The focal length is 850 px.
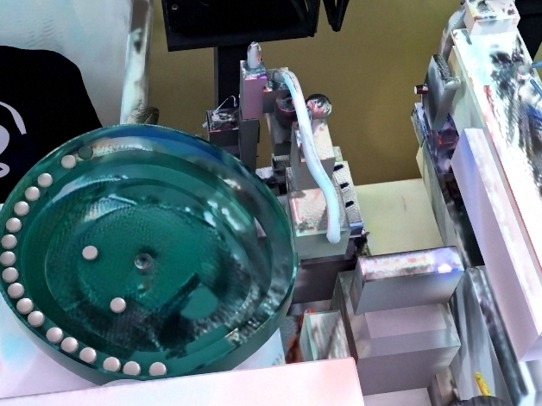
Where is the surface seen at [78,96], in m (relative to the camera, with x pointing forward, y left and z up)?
(1.550, 0.356, 0.197)

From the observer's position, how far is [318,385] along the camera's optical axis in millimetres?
564

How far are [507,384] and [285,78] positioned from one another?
0.35 m

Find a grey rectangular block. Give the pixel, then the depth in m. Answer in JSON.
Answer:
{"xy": [405, 296], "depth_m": 0.854}

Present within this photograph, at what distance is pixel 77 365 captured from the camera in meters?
0.75

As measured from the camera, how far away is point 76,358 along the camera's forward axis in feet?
2.43

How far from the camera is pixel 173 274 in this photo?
0.85 meters

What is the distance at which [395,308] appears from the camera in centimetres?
87.6

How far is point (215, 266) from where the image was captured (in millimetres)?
861

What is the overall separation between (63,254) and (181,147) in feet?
0.55

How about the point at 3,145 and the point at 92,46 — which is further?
the point at 92,46

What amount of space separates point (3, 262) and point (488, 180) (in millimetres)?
468

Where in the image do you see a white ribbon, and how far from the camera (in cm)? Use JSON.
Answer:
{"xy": [1, 141], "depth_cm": 147.9}

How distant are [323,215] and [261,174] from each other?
238 millimetres

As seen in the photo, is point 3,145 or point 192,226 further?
point 3,145

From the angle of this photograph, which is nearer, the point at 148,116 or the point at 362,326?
the point at 362,326

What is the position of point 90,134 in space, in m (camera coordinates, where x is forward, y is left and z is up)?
(0.872, 0.188, 0.072)

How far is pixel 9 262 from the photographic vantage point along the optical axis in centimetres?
80.5

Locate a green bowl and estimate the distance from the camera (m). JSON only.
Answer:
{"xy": [185, 220], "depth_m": 0.888}

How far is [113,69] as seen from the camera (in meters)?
1.70
